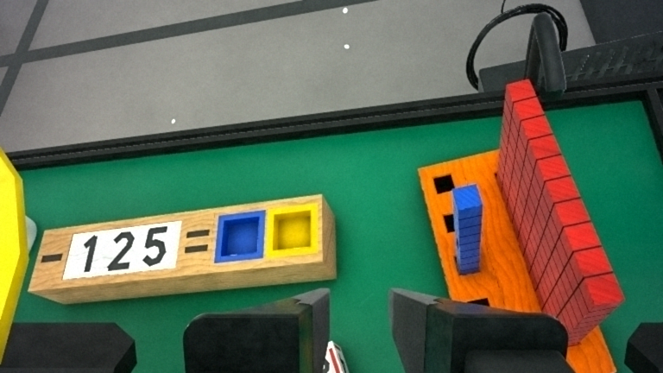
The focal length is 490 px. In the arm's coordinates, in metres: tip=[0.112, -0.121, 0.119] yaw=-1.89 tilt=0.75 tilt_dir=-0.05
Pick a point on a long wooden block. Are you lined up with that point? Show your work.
Long wooden block: pixel (274, 227)
Spot straight below the gripper: (412, 368)
Error right in the image ≈ -0.102 m
Error up in the image ≈ 0.109 m
Image right, in the arm's axes = (cos(yaw), sin(yaw)) = (cos(-1.89), sin(-1.89)) = (-0.314, -0.949)
Image up, in the arm's axes = (-sin(yaw), cos(yaw)) = (0.949, -0.314)
Move = error right × image right + error up × image up = -0.102 × (-0.314, -0.949) + 0.109 × (0.949, -0.314) = (0.135, 0.063) m
Target = tip + move = (0.112, -0.121) + (0.135, 0.063) = (0.247, -0.058) m
Length of the move = √(0.135² + 0.063²) = 0.149 m
Lined up (within 0.02 m)? 0.149 ≥ 0.02, so no
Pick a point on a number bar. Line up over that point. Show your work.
Number bar: pixel (140, 247)
Spot straight below the gripper: (412, 368)
Error right in the image ≈ -0.228 m
Error up in the image ≈ 0.103 m
Image right, in the arm's axes = (cos(yaw), sin(yaw)) = (cos(-1.89), sin(-1.89)) = (-0.314, -0.949)
Image up, in the arm's axes = (-sin(yaw), cos(yaw)) = (0.949, -0.314)
Move = error right × image right + error up × image up = -0.228 × (-0.314, -0.949) + 0.103 × (0.949, -0.314) = (0.169, 0.184) m
Target = tip + move = (0.112, -0.121) + (0.169, 0.184) = (0.281, 0.063) m
Length of the move = √(0.169² + 0.184²) = 0.250 m
Already lined up (within 0.02 m)? 0.250 ≥ 0.02, so no
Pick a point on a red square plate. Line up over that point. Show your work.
Red square plate: pixel (558, 261)
Spot straight below the gripper: (412, 368)
Error right in the image ≈ 0.098 m
Error up in the image ≈ 0.041 m
Image right, in the arm's axes = (cos(yaw), sin(yaw)) = (cos(-1.89), sin(-1.89)) = (-0.314, -0.949)
Image up, in the arm's axes = (-sin(yaw), cos(yaw)) = (0.949, -0.314)
Move = error right × image right + error up × image up = 0.098 × (-0.314, -0.949) + 0.041 × (0.949, -0.314) = (0.008, -0.106) m
Target = tip + move = (0.112, -0.121) + (0.008, -0.106) = (0.120, -0.227) m
Length of the move = √(0.008² + (-0.106)²) = 0.106 m
Already lined up (within 0.02 m)? 0.106 ≥ 0.02, so no
